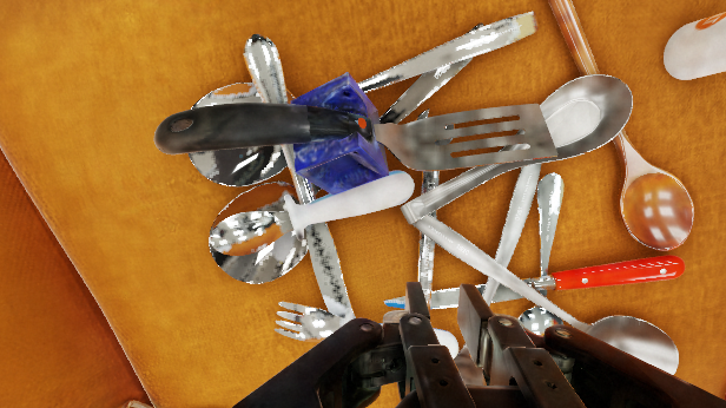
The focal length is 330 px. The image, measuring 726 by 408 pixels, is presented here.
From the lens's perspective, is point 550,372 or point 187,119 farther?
point 187,119

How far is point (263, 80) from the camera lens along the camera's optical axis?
0.665ft

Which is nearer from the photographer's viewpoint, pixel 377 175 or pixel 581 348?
pixel 581 348

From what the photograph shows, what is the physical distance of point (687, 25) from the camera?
19.8 centimetres

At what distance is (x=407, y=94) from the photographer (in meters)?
0.21

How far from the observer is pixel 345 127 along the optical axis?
0.18 m

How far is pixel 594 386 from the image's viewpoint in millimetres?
104

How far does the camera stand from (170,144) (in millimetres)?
173

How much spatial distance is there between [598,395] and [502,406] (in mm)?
50

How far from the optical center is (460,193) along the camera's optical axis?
0.22m

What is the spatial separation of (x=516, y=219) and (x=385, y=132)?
0.358 feet

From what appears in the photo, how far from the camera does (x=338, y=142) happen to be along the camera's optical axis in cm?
17.1

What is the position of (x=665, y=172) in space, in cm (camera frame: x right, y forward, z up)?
(20.1, 21.0, 2.1)

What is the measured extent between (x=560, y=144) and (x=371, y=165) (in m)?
0.13

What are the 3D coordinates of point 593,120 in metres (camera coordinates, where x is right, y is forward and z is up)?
(0.148, 0.208, 0.053)

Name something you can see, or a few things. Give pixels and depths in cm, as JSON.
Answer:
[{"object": "white handled utensil", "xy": [237, 237], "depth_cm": 20.0}, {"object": "shiny silver utensil", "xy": [451, 54], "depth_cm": 20.4}]

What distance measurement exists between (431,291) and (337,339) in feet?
0.50

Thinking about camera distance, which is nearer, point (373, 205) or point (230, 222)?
point (230, 222)
